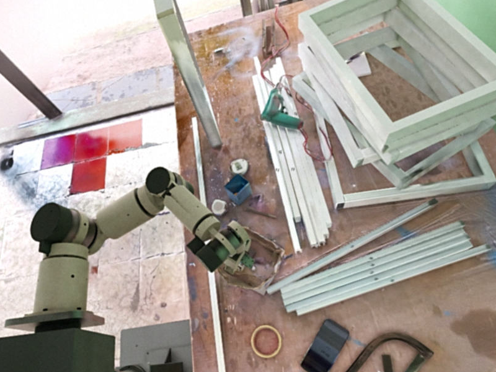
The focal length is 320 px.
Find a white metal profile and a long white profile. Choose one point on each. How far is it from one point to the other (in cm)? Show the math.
White metal profile: at (448, 228), depth ≈ 97.8 cm
Long white profile: at (290, 220), depth ≈ 109.1 cm
Difference across the image ≈ 46.7 cm
Depth difference = 109.1 - 97.8 = 11.3 cm
Distance = √(difference across the image² + depth difference²) = √(46.7² + 11.3²) = 48.0 cm
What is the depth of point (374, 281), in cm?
96.5
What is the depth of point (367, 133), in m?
1.003
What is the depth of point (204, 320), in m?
1.056
